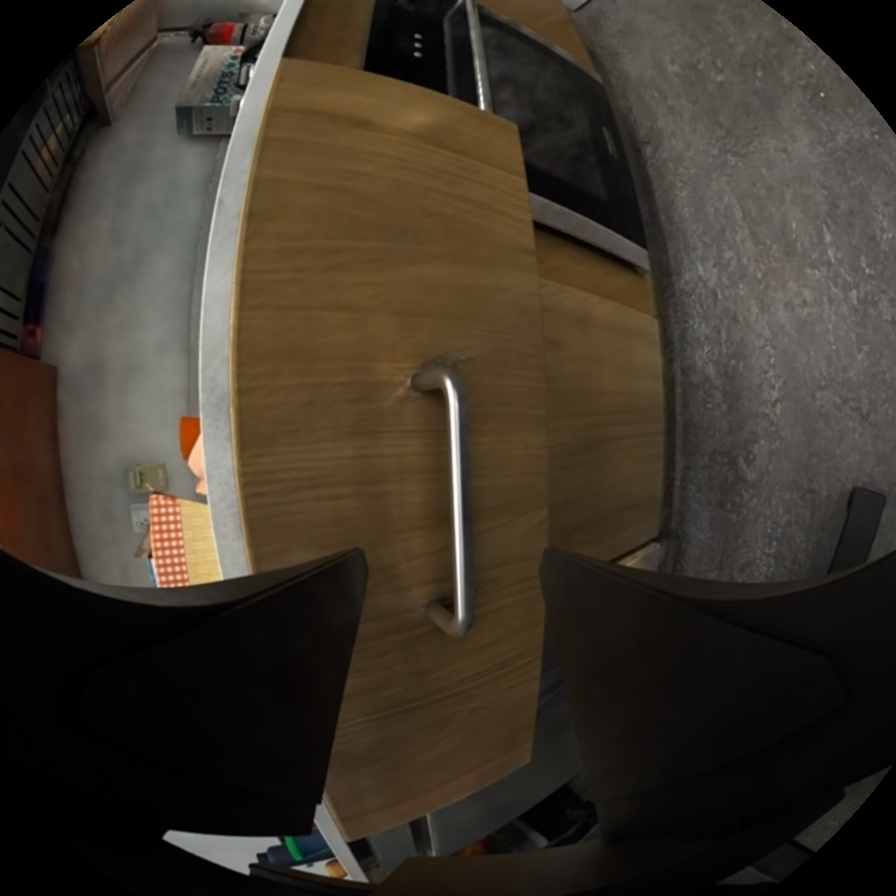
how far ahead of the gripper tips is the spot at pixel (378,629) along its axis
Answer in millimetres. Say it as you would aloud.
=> nine millimetres
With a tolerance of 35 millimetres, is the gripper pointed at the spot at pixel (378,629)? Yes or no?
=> no
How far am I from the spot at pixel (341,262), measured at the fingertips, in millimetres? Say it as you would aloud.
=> one hundred seventeen millimetres
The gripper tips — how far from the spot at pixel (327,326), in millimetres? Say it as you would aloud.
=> ninety-five millimetres
